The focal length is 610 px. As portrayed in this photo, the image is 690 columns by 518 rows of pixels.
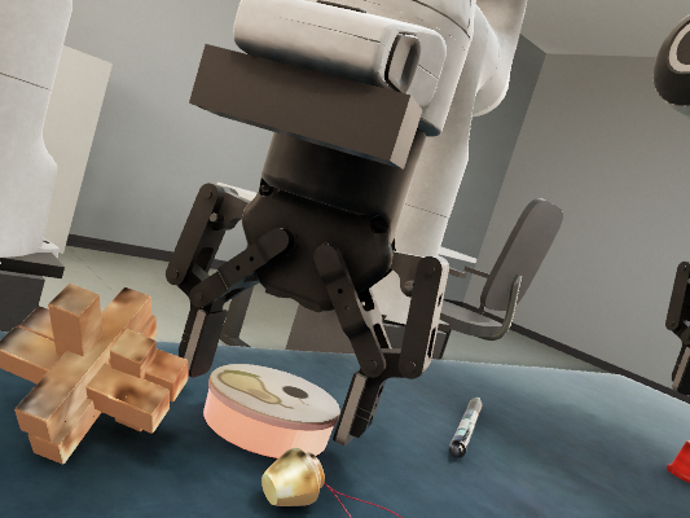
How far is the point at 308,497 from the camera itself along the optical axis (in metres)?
0.252

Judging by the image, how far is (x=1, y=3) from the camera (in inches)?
16.80

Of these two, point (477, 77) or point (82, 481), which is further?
point (477, 77)

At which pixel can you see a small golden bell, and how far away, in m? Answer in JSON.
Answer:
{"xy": [294, 486], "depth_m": 0.249}

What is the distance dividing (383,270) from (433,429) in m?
0.161

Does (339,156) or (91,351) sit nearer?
(91,351)

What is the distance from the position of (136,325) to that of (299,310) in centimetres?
55.4

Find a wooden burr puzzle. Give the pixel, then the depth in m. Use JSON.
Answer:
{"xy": [62, 352], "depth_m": 0.244}

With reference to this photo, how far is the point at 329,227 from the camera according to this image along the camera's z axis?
306 millimetres

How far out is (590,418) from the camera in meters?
0.580

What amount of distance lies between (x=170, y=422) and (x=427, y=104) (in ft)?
0.645

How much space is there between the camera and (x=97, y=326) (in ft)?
0.800

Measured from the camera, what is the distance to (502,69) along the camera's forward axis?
0.780m

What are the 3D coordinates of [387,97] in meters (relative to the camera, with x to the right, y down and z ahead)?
(0.016, -0.060, 0.229)

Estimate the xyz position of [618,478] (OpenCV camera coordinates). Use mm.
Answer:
(190, 153, 432)

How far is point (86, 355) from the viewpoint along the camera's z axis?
0.793 feet

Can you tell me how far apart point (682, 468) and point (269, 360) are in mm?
329

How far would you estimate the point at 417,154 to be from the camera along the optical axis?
30.1 cm

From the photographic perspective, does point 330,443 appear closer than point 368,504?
No
